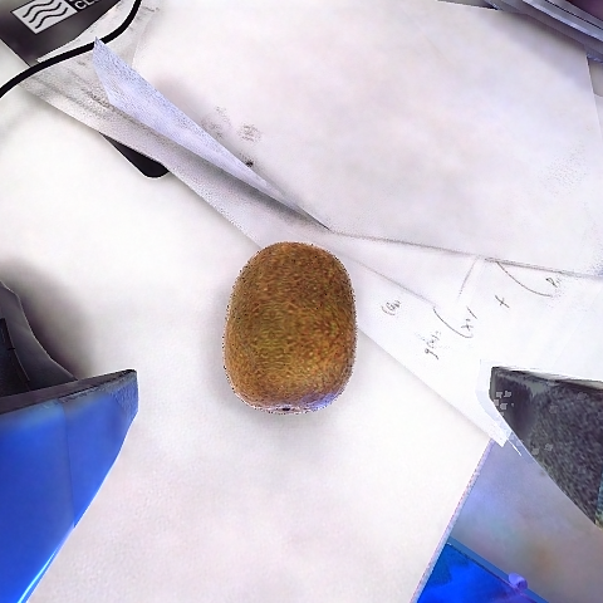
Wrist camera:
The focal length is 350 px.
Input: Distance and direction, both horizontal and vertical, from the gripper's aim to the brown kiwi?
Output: Move 0.1 in to the left and 0.6 in up to align with the brown kiwi.
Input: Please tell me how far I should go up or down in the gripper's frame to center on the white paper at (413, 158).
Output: Roughly 3.4 in up.
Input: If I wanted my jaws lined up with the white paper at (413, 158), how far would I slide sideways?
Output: 3.0 in to the right.
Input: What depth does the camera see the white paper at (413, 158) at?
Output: I'd estimate 8.1 in.
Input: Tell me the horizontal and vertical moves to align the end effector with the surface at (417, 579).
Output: Translate 1.9 in to the right and 3.8 in down.
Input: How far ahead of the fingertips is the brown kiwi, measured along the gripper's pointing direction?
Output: The brown kiwi is 1.2 in ahead.
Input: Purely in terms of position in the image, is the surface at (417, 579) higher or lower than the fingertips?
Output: The surface at (417, 579) is lower in the image.
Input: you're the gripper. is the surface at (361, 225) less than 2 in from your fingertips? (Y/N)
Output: N
